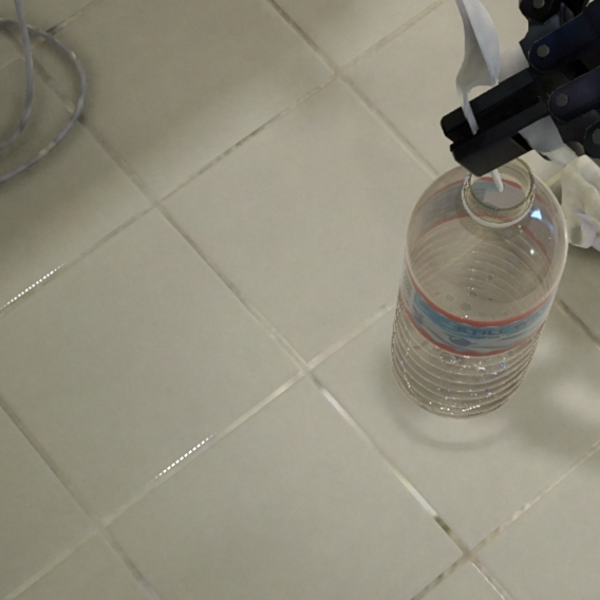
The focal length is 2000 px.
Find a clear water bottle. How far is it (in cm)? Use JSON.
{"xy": [461, 256], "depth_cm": 74.6}
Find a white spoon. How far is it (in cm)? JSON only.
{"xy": [471, 74], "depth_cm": 66.3}
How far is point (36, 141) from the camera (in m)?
0.955
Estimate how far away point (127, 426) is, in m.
0.883
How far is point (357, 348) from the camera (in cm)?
90.5
